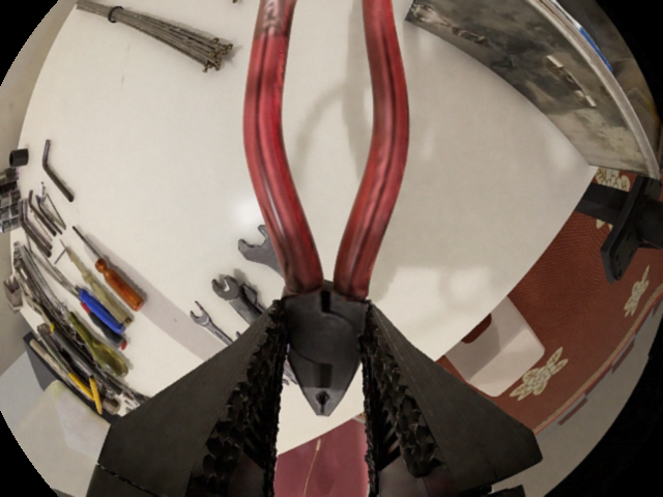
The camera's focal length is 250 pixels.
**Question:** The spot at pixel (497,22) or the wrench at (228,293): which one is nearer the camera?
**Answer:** spot at pixel (497,22)

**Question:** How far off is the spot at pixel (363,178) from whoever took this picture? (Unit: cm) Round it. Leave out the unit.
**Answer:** 8

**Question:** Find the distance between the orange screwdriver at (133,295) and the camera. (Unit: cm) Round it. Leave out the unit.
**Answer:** 19

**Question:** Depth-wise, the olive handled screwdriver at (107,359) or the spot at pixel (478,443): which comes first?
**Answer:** spot at pixel (478,443)

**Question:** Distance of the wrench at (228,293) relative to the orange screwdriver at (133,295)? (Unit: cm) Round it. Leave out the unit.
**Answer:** 11

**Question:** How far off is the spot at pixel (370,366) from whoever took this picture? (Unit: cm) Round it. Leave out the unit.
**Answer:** 8

